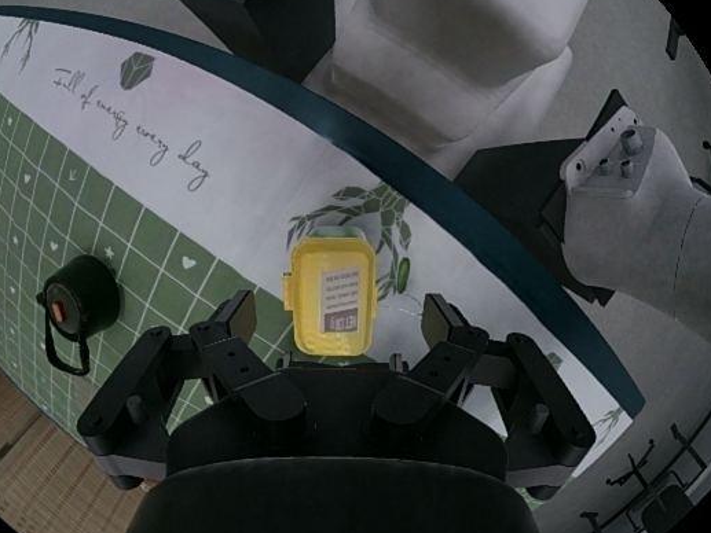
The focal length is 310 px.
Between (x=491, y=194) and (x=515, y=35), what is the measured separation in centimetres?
23.6

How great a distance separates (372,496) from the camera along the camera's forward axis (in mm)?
24

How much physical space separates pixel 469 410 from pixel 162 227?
1.319 ft

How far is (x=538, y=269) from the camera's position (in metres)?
0.284

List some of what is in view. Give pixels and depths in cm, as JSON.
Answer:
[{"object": "dark pot lid", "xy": [58, 309], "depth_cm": 19.6}, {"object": "dark green pot", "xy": [77, 278], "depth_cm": 21.2}, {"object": "yellow-lidded box", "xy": [323, 315], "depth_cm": 20.6}]

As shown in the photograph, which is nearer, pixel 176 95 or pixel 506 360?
pixel 506 360

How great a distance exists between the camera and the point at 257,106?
0.228 m

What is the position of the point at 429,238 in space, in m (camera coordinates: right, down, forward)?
(0.067, -0.026, 0.269)

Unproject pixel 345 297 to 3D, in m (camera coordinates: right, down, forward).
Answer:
(-0.006, 0.021, 0.203)

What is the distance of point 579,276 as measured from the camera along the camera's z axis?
10.88 inches

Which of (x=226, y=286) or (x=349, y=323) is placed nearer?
(x=349, y=323)

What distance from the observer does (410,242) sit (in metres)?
0.270

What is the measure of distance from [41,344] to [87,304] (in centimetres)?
25.2

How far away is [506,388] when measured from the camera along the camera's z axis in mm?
102

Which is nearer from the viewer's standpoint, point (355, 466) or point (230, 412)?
point (355, 466)

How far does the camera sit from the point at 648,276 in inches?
6.68

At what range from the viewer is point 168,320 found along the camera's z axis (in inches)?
11.03

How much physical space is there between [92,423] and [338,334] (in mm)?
173
